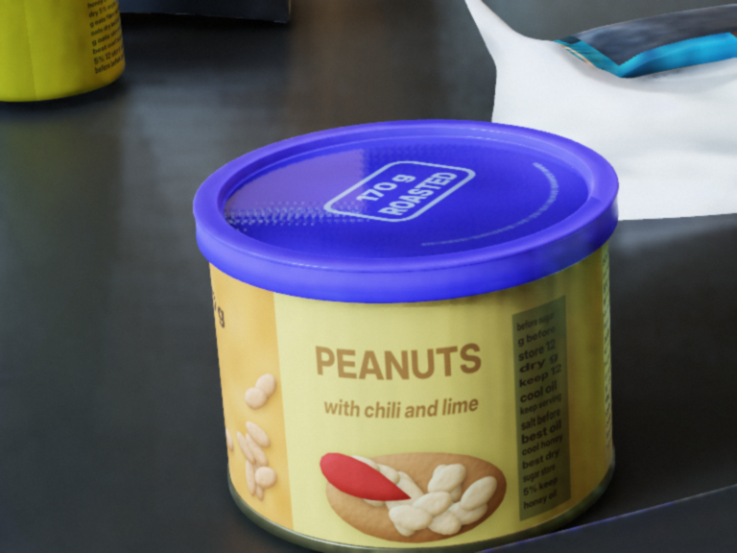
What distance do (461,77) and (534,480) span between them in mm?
317

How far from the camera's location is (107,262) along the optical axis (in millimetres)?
580

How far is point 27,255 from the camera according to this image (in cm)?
58.9

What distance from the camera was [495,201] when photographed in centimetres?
42.9

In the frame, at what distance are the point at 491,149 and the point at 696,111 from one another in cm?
22.2

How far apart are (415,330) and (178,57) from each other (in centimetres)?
38.0

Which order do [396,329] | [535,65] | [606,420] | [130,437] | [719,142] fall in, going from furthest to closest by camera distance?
[535,65], [719,142], [130,437], [606,420], [396,329]

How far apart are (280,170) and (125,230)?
0.156m

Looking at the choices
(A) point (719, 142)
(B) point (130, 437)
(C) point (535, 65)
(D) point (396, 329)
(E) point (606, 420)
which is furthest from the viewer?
(C) point (535, 65)

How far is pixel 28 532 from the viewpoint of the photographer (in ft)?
1.449

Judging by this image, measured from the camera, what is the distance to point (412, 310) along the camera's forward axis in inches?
15.71

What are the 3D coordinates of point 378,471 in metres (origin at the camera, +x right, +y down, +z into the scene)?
(0.002, 0.038, 0.413)

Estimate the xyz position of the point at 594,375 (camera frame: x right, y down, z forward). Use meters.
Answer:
(0.046, 0.020, 0.428)

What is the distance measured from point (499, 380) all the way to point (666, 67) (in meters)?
0.314

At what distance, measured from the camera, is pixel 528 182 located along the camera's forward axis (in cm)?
43.8

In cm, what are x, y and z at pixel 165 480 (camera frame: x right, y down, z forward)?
(-4.4, 4.4, 45.9)

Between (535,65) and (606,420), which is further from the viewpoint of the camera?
(535,65)

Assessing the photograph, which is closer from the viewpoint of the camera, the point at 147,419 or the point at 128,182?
the point at 147,419

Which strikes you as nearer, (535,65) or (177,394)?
(177,394)

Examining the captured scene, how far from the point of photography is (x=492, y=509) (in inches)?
16.46

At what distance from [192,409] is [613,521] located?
27.1cm

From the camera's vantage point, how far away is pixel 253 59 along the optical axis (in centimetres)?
75.4

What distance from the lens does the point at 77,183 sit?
2.106 ft
